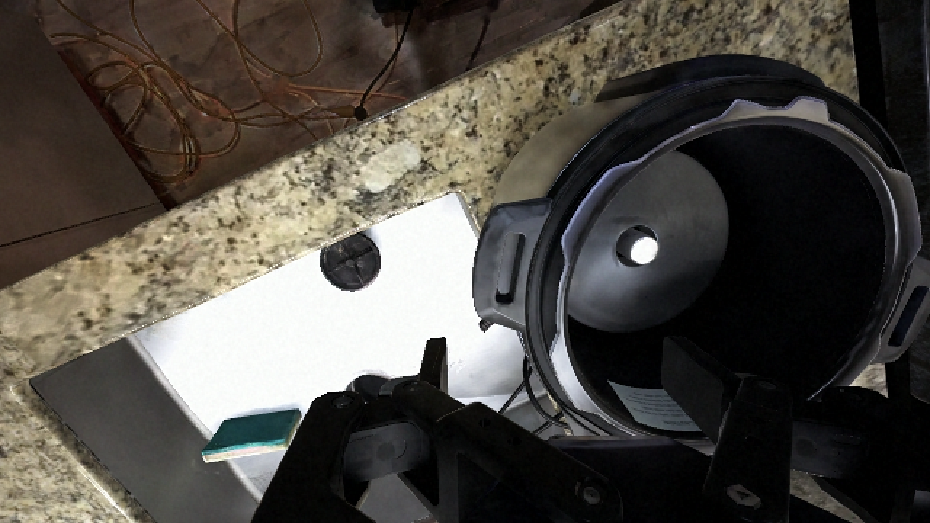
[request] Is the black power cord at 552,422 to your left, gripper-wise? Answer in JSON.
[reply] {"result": false}
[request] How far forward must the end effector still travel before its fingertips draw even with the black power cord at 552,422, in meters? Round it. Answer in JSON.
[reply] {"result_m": 0.26}
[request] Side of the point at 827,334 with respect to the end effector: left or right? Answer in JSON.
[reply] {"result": "right"}
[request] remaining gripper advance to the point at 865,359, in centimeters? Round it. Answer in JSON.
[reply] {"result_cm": 7}
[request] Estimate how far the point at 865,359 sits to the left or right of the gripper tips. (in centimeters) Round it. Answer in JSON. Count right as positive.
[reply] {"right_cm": 21}
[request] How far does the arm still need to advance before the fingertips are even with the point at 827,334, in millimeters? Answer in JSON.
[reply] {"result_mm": 89}
